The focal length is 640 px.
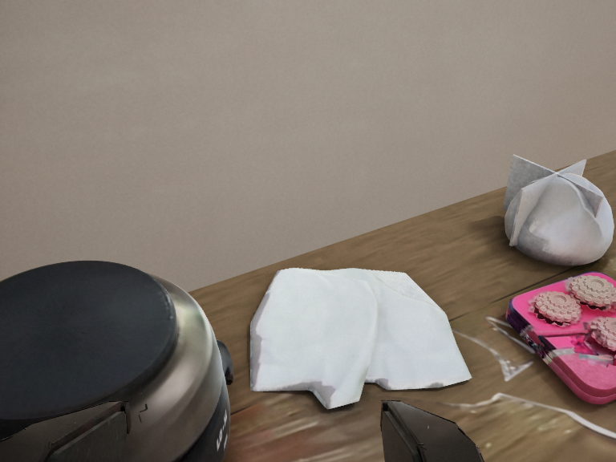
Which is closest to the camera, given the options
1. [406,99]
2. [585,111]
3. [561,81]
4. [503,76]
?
[406,99]

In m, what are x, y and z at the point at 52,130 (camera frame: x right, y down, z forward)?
(-0.251, -0.099, 0.628)

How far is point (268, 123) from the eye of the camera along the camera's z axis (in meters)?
0.76

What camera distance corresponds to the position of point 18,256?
2.209 ft

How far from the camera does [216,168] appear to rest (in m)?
0.75

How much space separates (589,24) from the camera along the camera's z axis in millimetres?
969

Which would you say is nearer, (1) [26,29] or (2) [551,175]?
(2) [551,175]

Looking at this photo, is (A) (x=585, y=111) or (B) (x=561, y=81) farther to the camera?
(A) (x=585, y=111)

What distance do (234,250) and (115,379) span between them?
0.56m

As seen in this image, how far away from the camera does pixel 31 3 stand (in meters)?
0.56

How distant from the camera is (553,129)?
3.447 feet

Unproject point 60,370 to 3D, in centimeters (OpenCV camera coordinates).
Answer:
(-10.3, 5.8, 26.7)

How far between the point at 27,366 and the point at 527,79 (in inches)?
34.14

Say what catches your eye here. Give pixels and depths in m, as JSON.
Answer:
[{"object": "white crumpled tissue", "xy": [325, 358], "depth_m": 0.372}, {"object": "beige molded flower", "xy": [593, 285], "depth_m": 0.415}]

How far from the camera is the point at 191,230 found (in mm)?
772

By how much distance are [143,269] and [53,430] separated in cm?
69.6

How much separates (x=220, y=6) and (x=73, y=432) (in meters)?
0.63

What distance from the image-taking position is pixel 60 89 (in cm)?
61.3
